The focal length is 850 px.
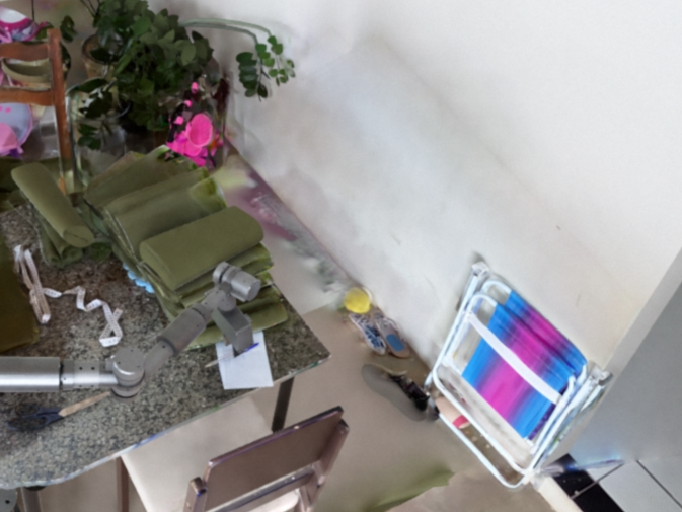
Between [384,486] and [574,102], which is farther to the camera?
[384,486]

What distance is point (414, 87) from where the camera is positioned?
2.761 metres

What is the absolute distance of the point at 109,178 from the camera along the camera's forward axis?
2405mm

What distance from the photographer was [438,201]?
284.7cm

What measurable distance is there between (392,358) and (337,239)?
552mm

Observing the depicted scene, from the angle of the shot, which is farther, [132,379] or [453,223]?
[453,223]

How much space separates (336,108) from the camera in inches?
124.49

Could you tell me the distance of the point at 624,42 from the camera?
207.7 centimetres

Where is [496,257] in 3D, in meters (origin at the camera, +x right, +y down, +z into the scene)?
(0.487, 0.003, 2.700)

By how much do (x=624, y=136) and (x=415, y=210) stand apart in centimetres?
92.8

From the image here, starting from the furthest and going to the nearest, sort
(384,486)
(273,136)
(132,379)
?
(273,136) → (384,486) → (132,379)

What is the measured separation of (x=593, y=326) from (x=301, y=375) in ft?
3.575

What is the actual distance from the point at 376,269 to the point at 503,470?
34.51 inches

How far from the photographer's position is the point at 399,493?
280.9 centimetres

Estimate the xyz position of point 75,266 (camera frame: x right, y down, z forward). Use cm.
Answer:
(-72.6, 2.8, 229.0)

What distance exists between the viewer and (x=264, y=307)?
7.422 ft

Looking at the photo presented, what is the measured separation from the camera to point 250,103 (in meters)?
3.690
